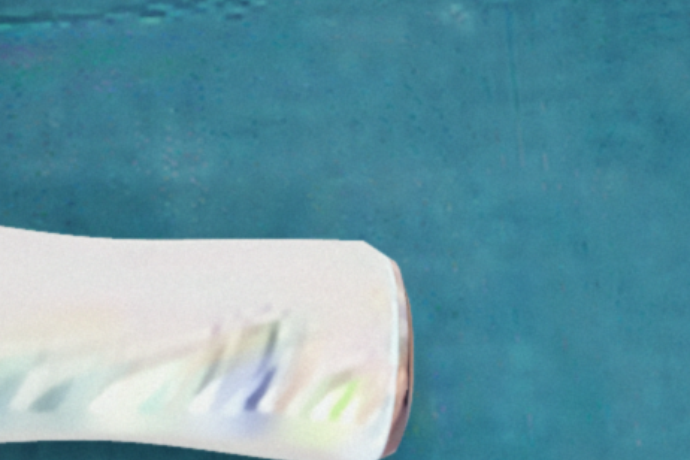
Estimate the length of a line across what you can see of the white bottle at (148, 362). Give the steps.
Physical size ≈ 5.8 cm
Endpoints: (145, 443), (155, 240)
Size in pixels = √((155 − 145)² + (443 − 240)²) = 203 px
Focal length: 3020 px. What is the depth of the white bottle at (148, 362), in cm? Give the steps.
Distance = focal length × physical size ÷ size in pixels = 3020 × 5.8 ÷ 203 = 86.3 cm
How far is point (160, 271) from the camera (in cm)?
84.9
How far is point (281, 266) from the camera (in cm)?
85.7
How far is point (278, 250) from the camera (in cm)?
86.3
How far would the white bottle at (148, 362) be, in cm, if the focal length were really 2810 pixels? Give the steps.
Distance = focal length × physical size ÷ size in pixels = 2810 × 5.8 ÷ 203 = 80.3 cm
